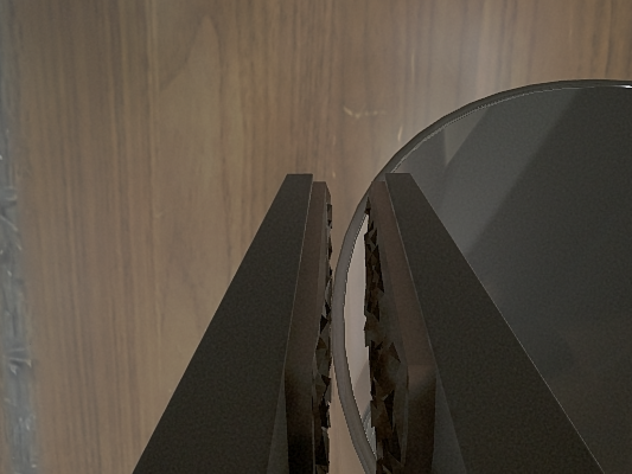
The estimated depth of point (209, 1) from the camera is 22.4 cm.
The estimated depth of point (218, 426) from the camera is 3.0 cm.
The estimated depth of point (148, 207) from the camera is 24.5 cm.
The estimated depth of point (139, 151) from the camera is 23.9 cm.
The estimated depth of point (39, 288) from the camera is 25.6 cm.
The estimated depth of point (160, 33) from the camera is 22.7 cm.
Between point (218, 426) and point (89, 279), the distance is 24.9 cm.
A string stretched from point (148, 207) to point (209, 1) would measure 9.9 cm.
